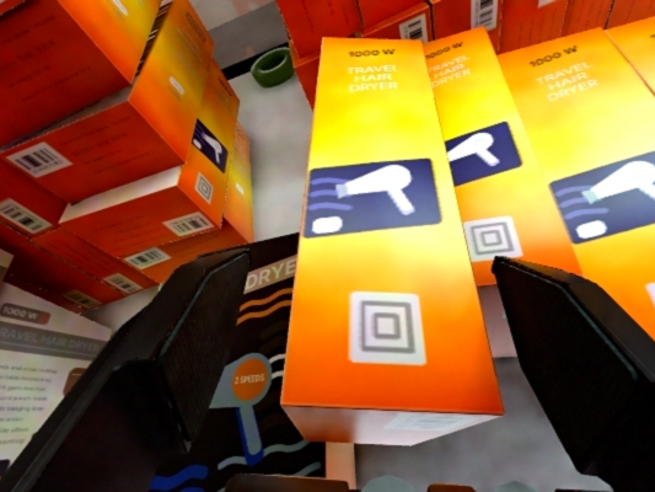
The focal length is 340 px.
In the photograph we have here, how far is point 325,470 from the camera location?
0.550 feet

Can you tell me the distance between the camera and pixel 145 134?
9.06 inches

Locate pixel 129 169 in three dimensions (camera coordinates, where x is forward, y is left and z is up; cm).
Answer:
(25.3, 14.7, 5.7)

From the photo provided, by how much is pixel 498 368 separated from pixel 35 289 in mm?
437

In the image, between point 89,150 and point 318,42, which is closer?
point 89,150

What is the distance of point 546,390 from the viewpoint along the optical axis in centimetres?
7.6

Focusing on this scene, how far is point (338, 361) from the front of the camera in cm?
8.8

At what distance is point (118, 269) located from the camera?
351mm

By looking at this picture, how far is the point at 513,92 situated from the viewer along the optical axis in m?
0.180

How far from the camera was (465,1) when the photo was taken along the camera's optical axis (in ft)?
0.848

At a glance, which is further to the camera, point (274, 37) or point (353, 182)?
point (274, 37)

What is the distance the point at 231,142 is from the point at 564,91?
11.04 inches

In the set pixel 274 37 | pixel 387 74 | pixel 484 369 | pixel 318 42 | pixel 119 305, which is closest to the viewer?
pixel 484 369

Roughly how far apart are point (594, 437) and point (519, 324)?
0.098 ft

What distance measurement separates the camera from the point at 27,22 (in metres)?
0.186

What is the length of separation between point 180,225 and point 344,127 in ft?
0.631

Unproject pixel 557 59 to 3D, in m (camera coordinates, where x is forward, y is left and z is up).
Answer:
(0.182, -0.125, 0.102)
